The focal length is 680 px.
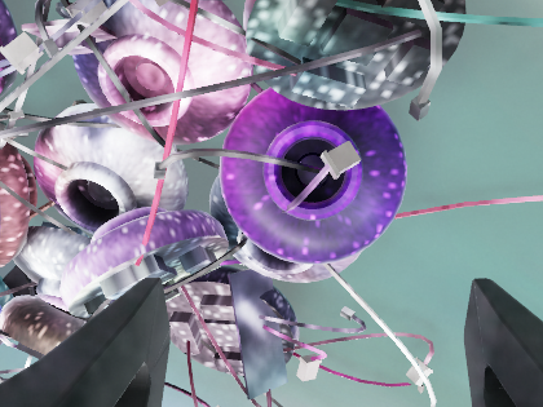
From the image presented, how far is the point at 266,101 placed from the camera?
0.148 m

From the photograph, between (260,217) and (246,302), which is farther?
(246,302)

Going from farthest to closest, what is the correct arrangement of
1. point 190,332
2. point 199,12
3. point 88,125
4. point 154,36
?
1. point 190,332
2. point 88,125
3. point 154,36
4. point 199,12

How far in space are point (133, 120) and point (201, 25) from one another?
0.028 meters

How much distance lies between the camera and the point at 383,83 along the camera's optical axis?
139 millimetres

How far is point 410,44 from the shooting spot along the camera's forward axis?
128mm

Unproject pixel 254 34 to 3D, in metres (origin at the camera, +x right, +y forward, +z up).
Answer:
(-0.003, 0.127, 0.032)

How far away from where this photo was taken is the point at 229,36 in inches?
5.68

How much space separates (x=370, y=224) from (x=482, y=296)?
0.045 metres

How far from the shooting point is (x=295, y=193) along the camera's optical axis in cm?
14.9

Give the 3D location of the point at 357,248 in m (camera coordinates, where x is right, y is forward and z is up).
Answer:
(0.019, 0.150, -0.010)

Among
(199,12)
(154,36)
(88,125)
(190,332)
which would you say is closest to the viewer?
(199,12)

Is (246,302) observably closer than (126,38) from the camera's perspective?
No

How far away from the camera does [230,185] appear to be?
5.89 inches

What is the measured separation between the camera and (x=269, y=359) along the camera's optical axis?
7.38 inches

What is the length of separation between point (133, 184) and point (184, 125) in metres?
0.025

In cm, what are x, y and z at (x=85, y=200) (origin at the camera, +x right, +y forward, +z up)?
(-5.0, 18.4, 0.1)

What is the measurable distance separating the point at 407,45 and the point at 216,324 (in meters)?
0.104

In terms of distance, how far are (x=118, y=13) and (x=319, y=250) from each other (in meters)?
0.066

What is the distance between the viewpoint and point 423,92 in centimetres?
8.6

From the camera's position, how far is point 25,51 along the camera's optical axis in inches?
5.40

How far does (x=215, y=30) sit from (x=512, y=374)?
0.091 m

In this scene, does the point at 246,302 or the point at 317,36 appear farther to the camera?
the point at 246,302
